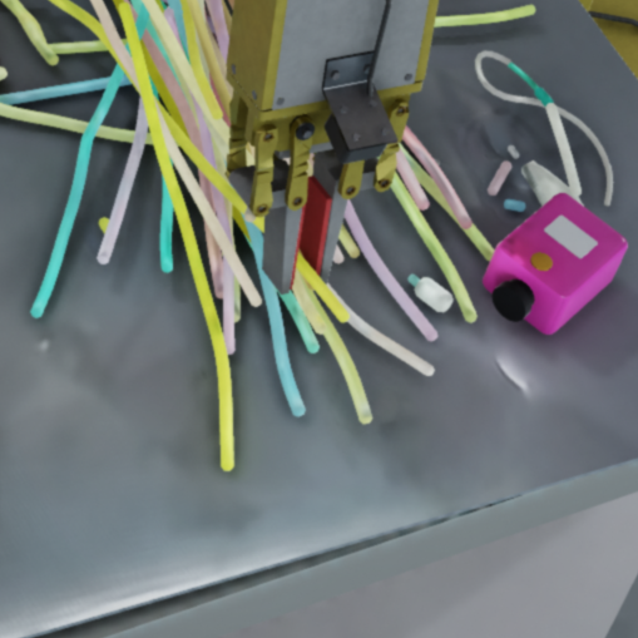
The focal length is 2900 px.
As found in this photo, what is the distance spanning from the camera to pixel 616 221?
162.1 centimetres

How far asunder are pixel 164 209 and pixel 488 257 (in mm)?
180

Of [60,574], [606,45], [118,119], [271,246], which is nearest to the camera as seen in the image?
[60,574]

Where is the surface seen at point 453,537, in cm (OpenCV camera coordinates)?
(6.9, 11.1, 148.4)

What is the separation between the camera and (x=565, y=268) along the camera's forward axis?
1540 mm

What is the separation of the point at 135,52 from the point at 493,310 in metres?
0.237

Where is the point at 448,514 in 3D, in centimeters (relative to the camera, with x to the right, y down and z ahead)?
(6.5, 9.9, 146.4)

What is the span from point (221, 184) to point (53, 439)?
0.179 metres

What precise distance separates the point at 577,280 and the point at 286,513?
0.215 meters

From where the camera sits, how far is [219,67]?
1582 mm

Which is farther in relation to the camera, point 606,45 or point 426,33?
point 606,45

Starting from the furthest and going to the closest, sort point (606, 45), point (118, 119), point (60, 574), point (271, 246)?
point (606, 45), point (118, 119), point (271, 246), point (60, 574)

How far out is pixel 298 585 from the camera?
1439 millimetres

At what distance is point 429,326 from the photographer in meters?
1.532

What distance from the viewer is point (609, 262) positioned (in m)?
1.553

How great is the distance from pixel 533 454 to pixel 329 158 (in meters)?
0.186

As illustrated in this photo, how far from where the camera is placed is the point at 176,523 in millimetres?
1423

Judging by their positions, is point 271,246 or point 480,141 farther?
point 480,141

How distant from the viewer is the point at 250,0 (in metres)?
1.383

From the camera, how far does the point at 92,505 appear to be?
141.9cm

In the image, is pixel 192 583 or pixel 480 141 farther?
pixel 480 141

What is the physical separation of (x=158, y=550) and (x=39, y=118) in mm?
282

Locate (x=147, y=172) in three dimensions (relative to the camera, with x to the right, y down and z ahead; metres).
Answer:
(-0.093, -0.079, 1.569)
